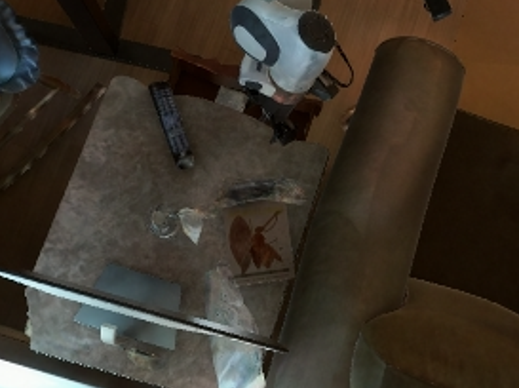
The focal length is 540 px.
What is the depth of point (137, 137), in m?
1.279
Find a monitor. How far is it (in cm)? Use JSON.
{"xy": [115, 309], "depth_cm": 99.3}
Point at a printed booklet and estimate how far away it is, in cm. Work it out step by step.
Position in the image: (246, 234)
Edges: (226, 245), (290, 237)
Size in the image = √((290 − 226)² + (245 − 237)²) = 64 px
Physical size ≈ 15.2 cm
Depth = focal length × physical size / size in the image = 540 × 15.2 / 64 = 128.2 cm
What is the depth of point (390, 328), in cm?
108.9
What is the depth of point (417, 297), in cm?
125.6
